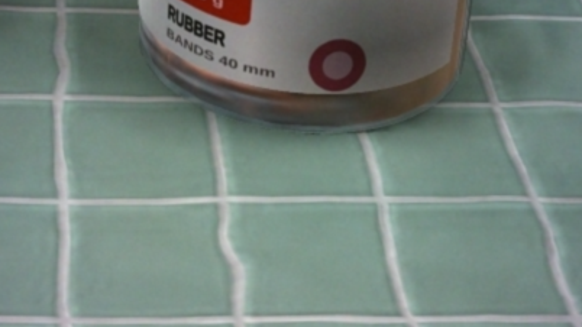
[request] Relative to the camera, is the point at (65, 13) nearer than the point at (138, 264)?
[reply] no
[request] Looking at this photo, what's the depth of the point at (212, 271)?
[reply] approx. 17.5 in
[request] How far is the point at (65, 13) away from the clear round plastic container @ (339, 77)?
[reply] approx. 3.6 in
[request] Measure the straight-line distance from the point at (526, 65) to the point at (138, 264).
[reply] approx. 5.6 in
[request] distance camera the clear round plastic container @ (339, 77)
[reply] approx. 19.1 in
